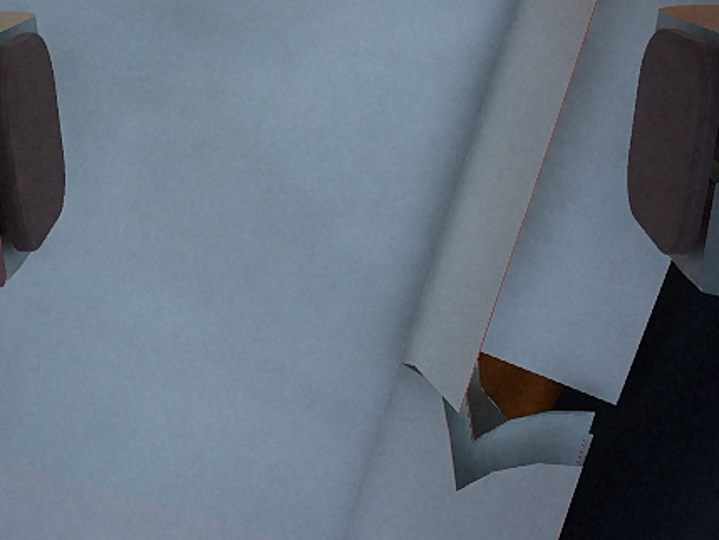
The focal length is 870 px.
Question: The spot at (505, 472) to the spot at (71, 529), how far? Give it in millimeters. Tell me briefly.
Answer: ~115 millimetres

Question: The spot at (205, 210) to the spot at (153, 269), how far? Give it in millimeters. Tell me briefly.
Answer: ~20 millimetres

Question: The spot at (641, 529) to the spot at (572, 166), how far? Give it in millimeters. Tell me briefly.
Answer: ~88 millimetres

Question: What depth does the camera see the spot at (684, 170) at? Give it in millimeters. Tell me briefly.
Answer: It's roughly 120 millimetres from the lens.

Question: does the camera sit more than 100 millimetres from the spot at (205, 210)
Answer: Yes.

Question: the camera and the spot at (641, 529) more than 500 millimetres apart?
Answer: No.

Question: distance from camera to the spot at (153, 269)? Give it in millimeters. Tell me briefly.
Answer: It's about 220 millimetres away.

